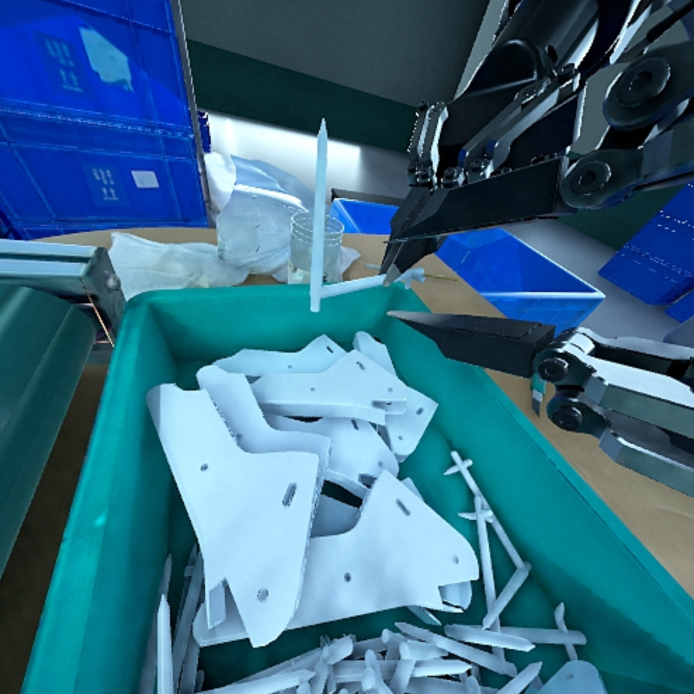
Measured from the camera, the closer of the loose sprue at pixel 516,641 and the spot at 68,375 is the loose sprue at pixel 516,641.
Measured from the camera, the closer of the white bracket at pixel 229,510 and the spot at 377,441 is the white bracket at pixel 229,510.
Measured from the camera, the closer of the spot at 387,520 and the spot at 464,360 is the spot at 464,360.
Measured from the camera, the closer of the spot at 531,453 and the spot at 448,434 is the spot at 531,453.
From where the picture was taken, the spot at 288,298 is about 245 mm away.
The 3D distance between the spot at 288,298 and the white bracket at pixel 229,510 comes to 176 mm.
